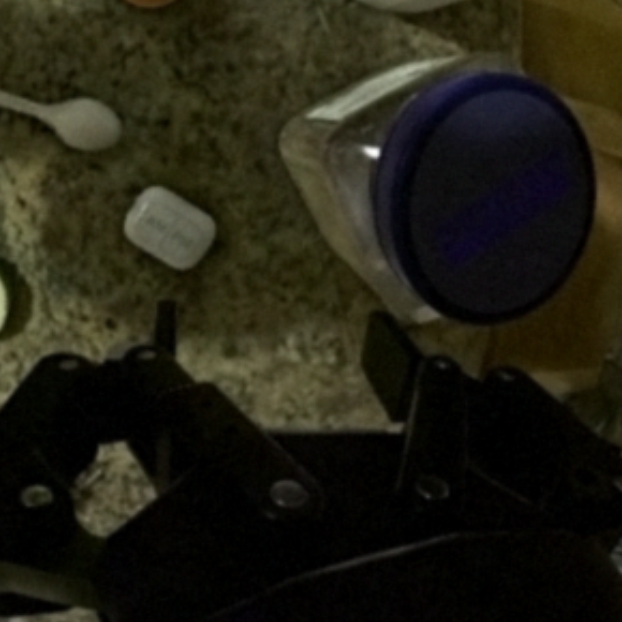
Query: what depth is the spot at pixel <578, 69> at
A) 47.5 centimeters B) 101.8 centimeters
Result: A
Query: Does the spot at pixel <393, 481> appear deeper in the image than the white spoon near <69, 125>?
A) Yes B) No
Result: B
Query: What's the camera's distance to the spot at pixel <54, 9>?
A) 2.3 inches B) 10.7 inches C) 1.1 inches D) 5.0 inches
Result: B
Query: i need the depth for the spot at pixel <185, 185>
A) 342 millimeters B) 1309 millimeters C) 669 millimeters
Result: A
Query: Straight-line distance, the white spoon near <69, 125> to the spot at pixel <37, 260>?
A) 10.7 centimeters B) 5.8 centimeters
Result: A
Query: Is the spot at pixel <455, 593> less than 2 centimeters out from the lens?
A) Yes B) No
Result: B
